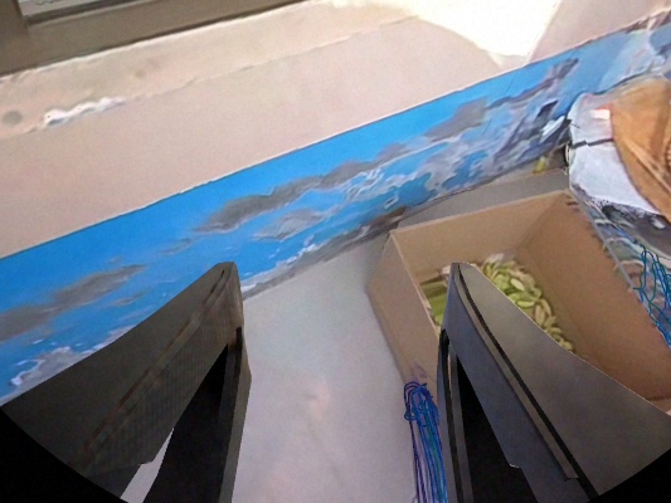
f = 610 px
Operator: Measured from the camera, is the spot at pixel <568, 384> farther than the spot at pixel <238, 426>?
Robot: No
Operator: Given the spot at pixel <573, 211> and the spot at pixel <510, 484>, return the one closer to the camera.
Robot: The spot at pixel <510, 484>
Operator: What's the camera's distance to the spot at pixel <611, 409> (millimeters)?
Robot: 60 millimetres
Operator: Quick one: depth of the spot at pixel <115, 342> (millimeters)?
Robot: 76 millimetres
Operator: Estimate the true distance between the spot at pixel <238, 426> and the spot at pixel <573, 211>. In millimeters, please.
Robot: 1715 millimetres
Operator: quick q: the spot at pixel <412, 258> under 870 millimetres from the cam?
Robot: No
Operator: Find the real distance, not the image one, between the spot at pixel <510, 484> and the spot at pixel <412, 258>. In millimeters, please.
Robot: 1600 millimetres
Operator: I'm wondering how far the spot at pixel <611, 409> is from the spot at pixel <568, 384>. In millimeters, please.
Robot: 6 millimetres
